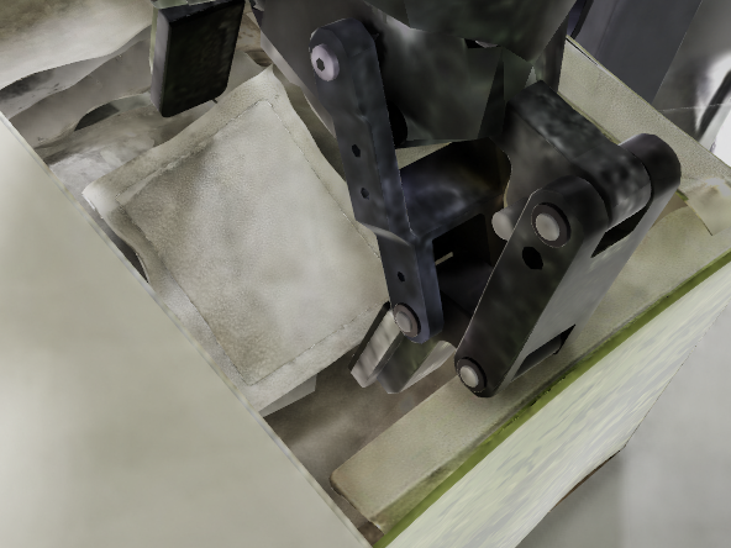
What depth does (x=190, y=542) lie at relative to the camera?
17.6cm

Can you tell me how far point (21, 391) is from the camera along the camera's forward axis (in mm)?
189

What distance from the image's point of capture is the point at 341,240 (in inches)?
10.80

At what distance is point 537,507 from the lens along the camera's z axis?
11.23 inches

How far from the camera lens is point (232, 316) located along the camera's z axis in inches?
10.11

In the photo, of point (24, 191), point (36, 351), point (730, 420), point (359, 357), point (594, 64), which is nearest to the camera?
point (36, 351)

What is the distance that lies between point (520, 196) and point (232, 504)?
75 mm

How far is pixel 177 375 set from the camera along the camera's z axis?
195 millimetres

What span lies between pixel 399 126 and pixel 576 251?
44 mm

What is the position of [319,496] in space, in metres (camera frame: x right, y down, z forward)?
(-0.009, 0.041, 0.185)

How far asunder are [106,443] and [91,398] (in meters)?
0.01

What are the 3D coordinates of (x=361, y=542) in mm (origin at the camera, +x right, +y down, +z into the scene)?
(-1, 48, 181)

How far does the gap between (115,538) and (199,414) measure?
0.093 feet

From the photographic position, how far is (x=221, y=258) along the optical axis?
262 millimetres

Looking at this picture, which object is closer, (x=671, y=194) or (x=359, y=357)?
(x=671, y=194)

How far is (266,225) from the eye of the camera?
0.879 ft

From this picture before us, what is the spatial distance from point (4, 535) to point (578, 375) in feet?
0.37

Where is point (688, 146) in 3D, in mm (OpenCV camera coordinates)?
(79, -31, 249)

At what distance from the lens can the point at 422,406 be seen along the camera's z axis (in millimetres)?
207

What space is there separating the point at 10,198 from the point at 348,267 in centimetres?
9.2

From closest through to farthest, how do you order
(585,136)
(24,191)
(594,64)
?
(585,136) < (24,191) < (594,64)

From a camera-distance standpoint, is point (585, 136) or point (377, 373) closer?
point (585, 136)

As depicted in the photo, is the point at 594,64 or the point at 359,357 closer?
the point at 359,357
